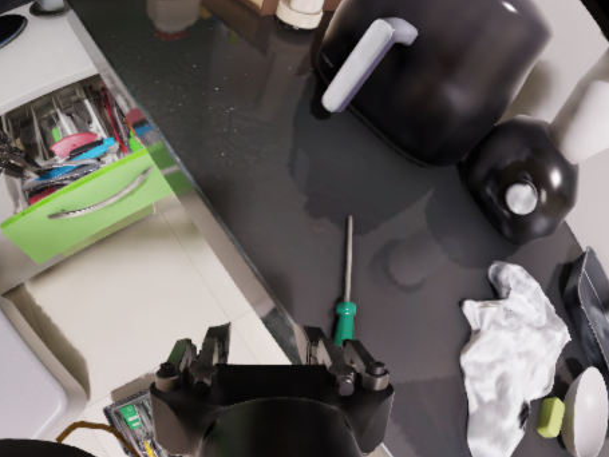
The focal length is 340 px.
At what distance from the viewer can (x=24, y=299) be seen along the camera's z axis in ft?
2.79

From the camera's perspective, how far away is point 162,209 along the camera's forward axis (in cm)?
117.0

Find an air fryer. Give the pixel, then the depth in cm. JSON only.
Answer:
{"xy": [412, 75], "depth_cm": 34.8}

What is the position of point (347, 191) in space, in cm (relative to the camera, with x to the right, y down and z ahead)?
(4.9, -4.1, 37.7)

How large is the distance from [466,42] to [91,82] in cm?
82.8

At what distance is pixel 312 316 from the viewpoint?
0.29 m

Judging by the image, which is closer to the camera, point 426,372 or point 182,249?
point 426,372

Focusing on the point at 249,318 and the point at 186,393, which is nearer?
the point at 186,393

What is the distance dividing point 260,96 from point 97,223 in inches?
15.64

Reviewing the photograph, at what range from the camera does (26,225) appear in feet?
1.31

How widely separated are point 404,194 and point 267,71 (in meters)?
0.25

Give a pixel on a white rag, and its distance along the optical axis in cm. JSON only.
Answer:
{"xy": [497, 405], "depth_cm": 29.8}

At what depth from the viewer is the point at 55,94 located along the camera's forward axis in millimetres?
605

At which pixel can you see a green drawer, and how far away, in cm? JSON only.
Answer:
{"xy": [42, 219], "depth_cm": 42.2}

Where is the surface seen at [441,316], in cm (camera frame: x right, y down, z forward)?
(15.2, 9.3, 34.2)

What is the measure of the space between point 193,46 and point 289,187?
279 mm

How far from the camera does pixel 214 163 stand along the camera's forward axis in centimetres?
33.8

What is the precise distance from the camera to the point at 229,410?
0.08m

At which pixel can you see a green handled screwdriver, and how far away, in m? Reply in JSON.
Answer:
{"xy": [340, 333], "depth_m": 0.278}

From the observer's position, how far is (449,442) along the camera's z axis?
277 millimetres

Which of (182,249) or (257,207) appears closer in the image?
(257,207)
